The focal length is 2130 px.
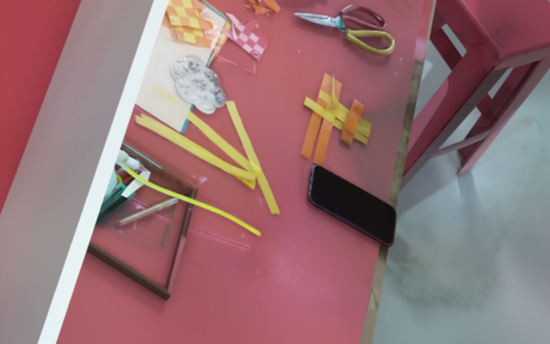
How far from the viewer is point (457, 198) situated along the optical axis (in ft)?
15.841

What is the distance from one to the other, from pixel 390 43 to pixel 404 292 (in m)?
0.959

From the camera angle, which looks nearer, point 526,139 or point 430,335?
point 430,335

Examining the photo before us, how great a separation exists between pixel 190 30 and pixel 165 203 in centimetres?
38.1

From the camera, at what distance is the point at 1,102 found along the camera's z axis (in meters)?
3.113

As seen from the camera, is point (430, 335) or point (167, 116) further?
point (430, 335)

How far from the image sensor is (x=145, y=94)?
3297 millimetres

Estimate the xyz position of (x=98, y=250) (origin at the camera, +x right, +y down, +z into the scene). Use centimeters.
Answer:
(-25.1, 11.1, 303.0)

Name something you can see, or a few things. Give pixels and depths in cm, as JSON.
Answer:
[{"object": "brown tray", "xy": [180, 244], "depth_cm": 313.2}, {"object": "orange paper strip", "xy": [349, 136], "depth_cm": 352.0}, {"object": "scissors", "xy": [377, 31], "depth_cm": 370.8}, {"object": "yellow paper strip", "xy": [222, 142], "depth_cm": 334.0}, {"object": "black phone", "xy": [379, 216], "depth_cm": 344.2}]

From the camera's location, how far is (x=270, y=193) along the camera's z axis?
10.937 ft

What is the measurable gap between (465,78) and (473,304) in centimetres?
53.0

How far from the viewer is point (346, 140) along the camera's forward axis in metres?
3.509

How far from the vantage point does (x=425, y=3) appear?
3871 millimetres

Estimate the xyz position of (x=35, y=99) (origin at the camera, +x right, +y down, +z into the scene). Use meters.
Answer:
(-0.354, -0.106, 3.157)

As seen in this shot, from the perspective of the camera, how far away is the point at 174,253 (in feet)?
10.291

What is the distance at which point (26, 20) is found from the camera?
10.637ft

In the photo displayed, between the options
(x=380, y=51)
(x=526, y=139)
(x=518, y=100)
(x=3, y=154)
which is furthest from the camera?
(x=526, y=139)

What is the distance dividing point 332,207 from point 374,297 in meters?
0.160
